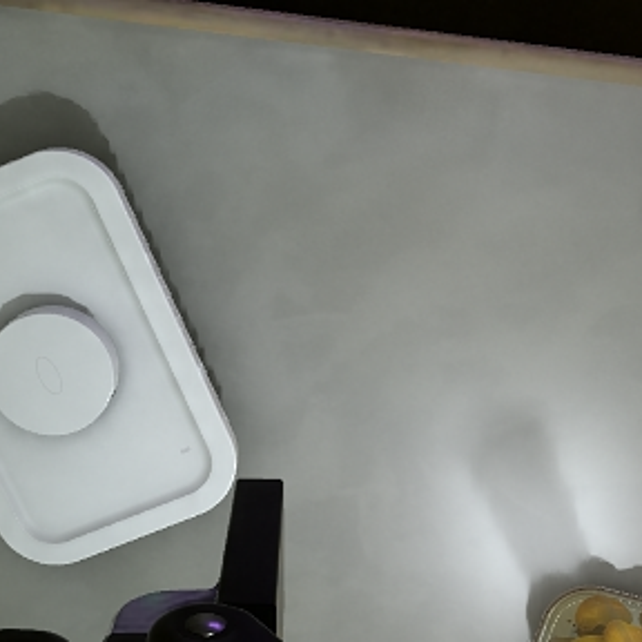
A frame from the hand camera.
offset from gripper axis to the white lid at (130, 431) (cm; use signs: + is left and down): 11.1, 8.6
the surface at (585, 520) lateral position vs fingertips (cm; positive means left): -8.5
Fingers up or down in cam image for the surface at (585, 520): down
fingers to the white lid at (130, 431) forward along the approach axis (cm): 25.8
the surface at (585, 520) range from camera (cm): 48.7
